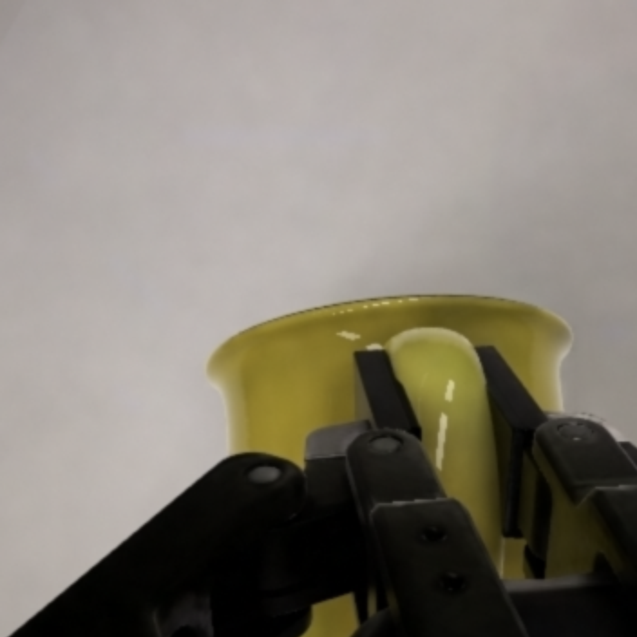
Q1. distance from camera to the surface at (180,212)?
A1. 32.2 centimetres

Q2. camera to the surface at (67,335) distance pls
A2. 30.4 centimetres

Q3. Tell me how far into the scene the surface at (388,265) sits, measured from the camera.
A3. 31.7 centimetres

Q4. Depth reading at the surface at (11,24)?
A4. 34.8 centimetres

